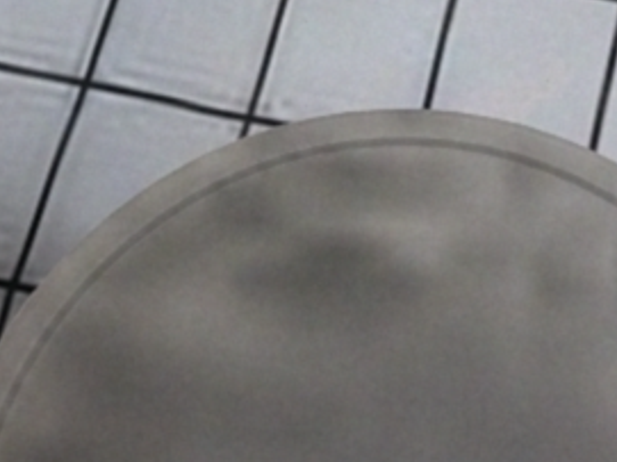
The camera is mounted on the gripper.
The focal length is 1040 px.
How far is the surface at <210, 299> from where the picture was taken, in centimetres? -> approximately 7.0 centimetres
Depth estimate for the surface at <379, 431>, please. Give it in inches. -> approximately 2.6 inches
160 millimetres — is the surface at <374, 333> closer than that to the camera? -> yes
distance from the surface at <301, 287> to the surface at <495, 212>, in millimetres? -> approximately 14 millimetres
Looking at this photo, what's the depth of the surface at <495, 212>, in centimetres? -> approximately 6.9 centimetres
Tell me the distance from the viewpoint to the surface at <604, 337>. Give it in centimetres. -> approximately 6.6 centimetres
